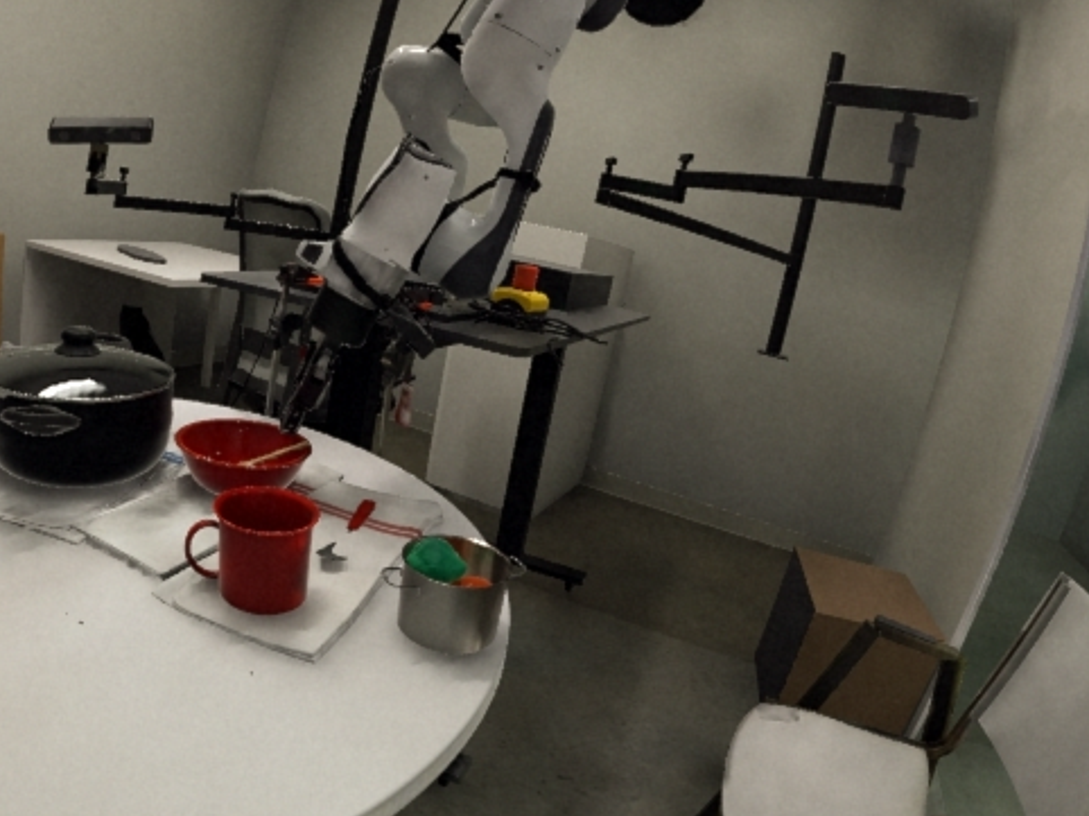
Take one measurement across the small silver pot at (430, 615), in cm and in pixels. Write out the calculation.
Actual span: about 9.5 cm
Edge pixels: (393, 567), (498, 616)
Apparent span = sqrt((498 - 393)^2 + (616 - 567)^2) = 116 px
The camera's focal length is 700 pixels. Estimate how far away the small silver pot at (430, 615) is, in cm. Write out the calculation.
Distance from the camera = focal length * actual span / apparent span = 700 * 9.5 / 116 = 57.3 cm
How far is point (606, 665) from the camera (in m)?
1.811
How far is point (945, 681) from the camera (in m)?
1.062
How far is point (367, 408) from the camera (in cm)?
106.2
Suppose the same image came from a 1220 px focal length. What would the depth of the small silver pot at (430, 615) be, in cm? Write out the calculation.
Distance from the camera = focal length * actual span / apparent span = 1220 * 9.5 / 116 = 99.9 cm
